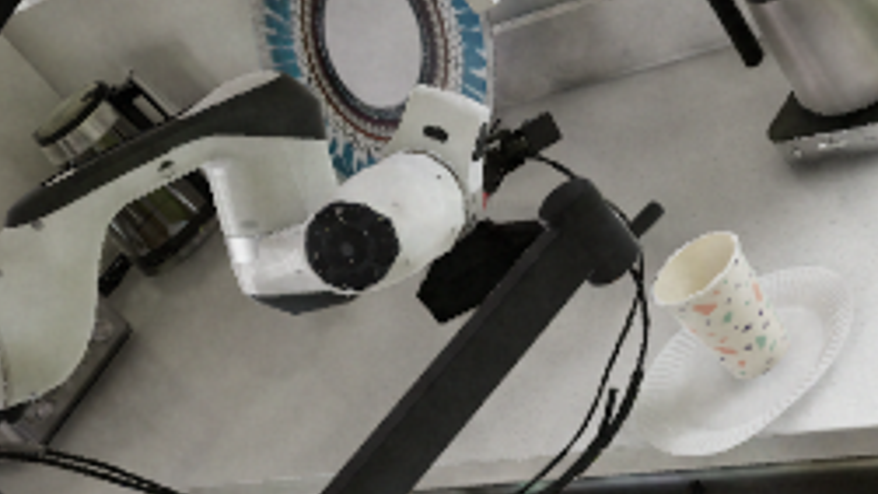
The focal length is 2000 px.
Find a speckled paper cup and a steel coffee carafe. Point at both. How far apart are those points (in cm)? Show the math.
Speckled paper cup: pixel (732, 299), depth ≈ 170.8 cm
Steel coffee carafe: pixel (858, 33), depth ≈ 185.6 cm
Gap across the image ≈ 28.9 cm
Depth gap = 185.6 - 170.8 = 14.8 cm
Straight-line distance = √(gap across the image² + depth gap²) = √(28.9² + 14.8²) = 32.5 cm
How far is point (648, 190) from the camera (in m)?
2.15
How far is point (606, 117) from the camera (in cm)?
235.0
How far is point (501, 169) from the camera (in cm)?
171.4
